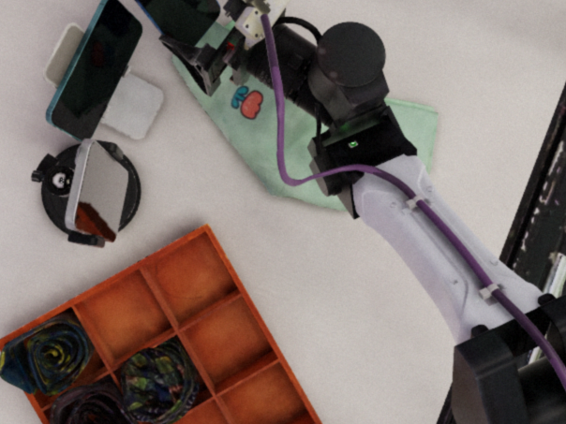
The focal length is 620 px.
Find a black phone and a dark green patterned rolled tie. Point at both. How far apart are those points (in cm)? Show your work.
Black phone: pixel (105, 32), depth ≈ 64.5 cm
Dark green patterned rolled tie: pixel (157, 399), depth ≈ 67.2 cm
Offset across the image ≈ 39.1 cm
Depth offset = 67.2 − 64.5 = 2.7 cm
Total distance = √(offset across the image² + depth offset²) = √(39.1² + 2.7²) = 39.2 cm
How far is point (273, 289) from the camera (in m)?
0.751
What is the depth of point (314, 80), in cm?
53.3
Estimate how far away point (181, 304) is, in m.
0.736
